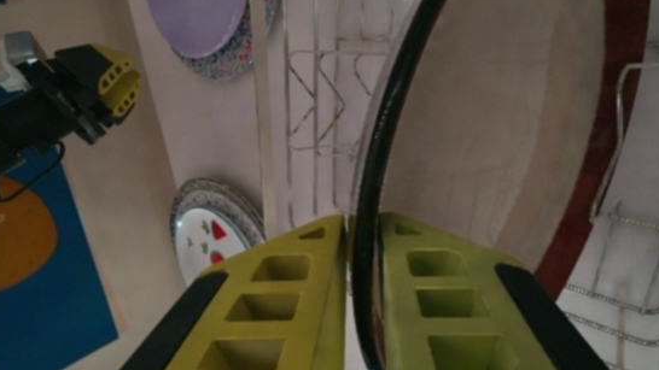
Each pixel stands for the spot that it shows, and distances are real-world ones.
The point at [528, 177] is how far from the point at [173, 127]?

56.1 cm

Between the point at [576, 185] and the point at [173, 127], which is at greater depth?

the point at [173, 127]

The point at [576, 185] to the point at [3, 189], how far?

67.5 cm

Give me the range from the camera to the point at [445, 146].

12.5 cm

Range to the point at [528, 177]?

17.8 cm

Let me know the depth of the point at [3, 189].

53.4 cm

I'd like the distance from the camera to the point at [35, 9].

55.8 cm

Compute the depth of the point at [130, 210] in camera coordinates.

65.6 cm

